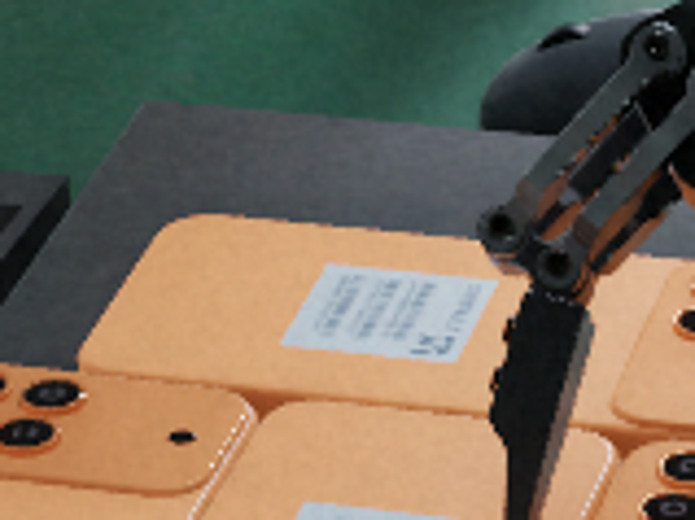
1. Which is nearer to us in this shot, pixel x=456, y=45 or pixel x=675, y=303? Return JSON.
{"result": "pixel x=675, y=303"}
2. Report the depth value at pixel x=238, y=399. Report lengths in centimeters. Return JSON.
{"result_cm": 103.0}
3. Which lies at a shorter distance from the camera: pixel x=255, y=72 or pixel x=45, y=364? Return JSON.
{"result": "pixel x=45, y=364"}
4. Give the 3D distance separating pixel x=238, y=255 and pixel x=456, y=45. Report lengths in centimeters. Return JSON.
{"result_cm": 23.3}
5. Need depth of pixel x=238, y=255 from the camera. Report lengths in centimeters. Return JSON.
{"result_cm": 109.2}
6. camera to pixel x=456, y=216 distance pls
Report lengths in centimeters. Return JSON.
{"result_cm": 112.4}
